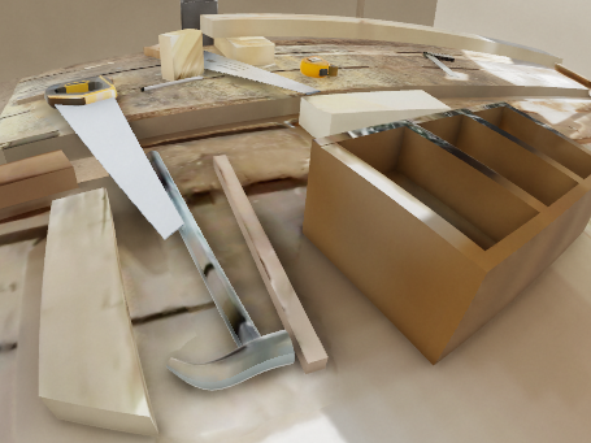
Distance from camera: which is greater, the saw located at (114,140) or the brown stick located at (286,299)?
The saw

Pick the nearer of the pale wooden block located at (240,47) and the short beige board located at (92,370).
The short beige board

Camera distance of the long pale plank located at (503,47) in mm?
1238 millimetres

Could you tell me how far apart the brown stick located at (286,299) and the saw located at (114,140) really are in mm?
372 millimetres

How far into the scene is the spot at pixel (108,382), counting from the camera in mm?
255 millimetres

